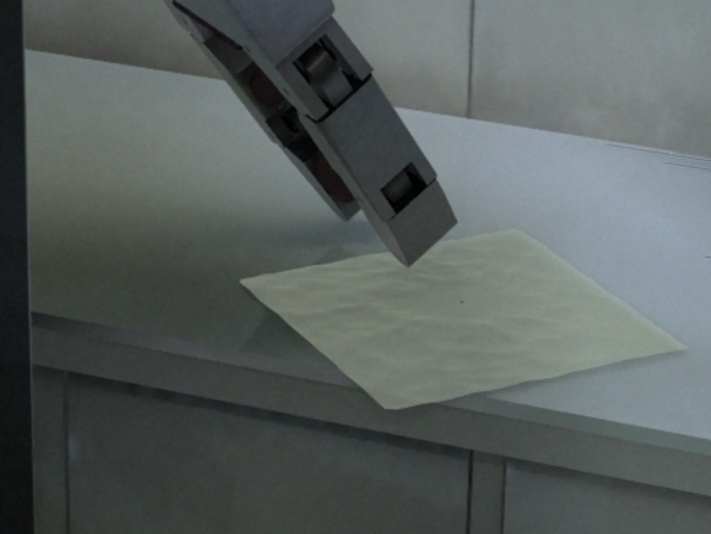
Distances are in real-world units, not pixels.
Prompt: how far apart the spot at x=136, y=481 and the spot at x=253, y=28
Reply in plain English.
Response: My estimate is 0.28 metres.

Prompt: Along the viewing direction, how far away is the thin square sheet at x=407, y=351? Reply in plain English.
Response: About 1.43 metres from the camera.

Prompt: Give me the depth of the spot at x=215, y=139. Reply in plain English.
Response: The depth is 1.68 metres.

Prompt: Is the separation between the spot at x=208, y=255 and the camera under 0.82 metres?
Response: No

Prompt: How far is the spot at x=400, y=224 from where the picture was taken? Reply in plain English.
Response: 1.46 metres.

